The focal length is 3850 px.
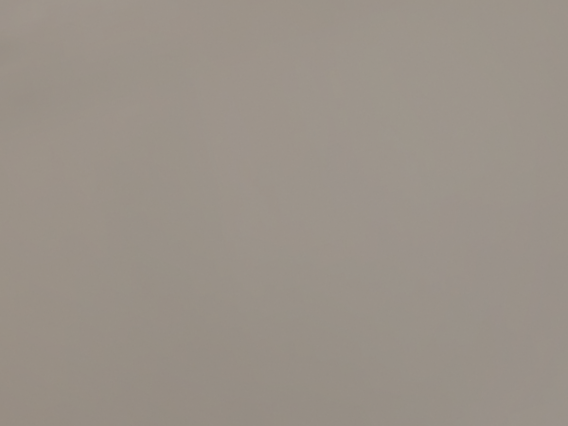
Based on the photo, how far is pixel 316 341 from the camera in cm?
32.9

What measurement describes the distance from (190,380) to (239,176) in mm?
18

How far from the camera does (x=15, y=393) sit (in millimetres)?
318

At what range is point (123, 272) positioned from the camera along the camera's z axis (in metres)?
0.32

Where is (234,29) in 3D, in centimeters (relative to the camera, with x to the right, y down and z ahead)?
(-0.4, -1.5, 32.1)

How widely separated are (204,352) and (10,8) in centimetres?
3.4

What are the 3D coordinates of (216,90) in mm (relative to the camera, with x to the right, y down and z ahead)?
(-6, -10, 322)

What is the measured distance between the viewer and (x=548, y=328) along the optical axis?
33.8cm

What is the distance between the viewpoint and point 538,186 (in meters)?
0.34

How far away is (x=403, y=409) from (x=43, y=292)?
0.117 feet

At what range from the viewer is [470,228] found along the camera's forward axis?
33.3cm

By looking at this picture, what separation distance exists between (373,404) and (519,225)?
20 mm

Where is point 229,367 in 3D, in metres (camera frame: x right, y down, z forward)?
(-0.005, 0.013, 0.325)

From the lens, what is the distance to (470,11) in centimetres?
33.1

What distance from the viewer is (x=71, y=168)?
0.32 meters

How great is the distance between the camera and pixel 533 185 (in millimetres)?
335
